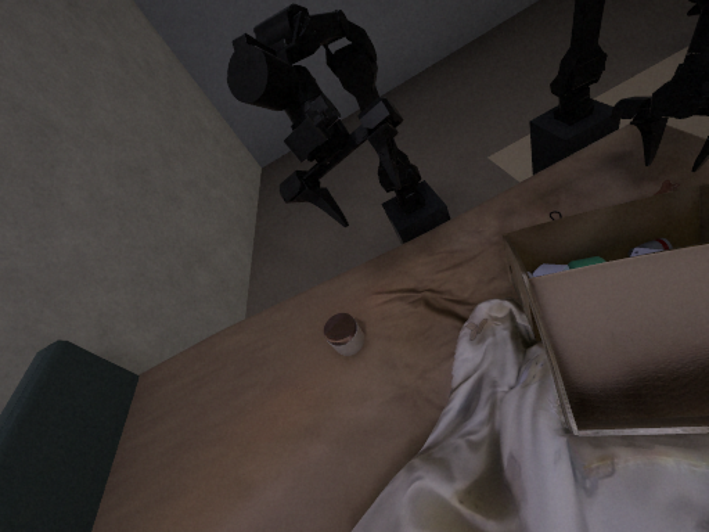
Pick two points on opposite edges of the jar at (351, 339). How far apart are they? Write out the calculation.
Real size ≈ 6.3 cm
Endpoints: (337, 351), (362, 331)
Apparent size = √((362 - 337)² + (351 - 331)²) = 32 px
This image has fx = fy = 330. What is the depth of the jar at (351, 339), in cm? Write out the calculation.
Distance from the camera = focal length · real size / apparent size = 330 · 6.3 / 32 = 65.0 cm
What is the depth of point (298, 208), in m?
2.01
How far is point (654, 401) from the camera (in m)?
0.33
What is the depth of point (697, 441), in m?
0.29
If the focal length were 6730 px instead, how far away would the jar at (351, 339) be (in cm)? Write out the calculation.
Distance from the camera = focal length · real size / apparent size = 6730 · 6.3 / 32 = 1325.0 cm
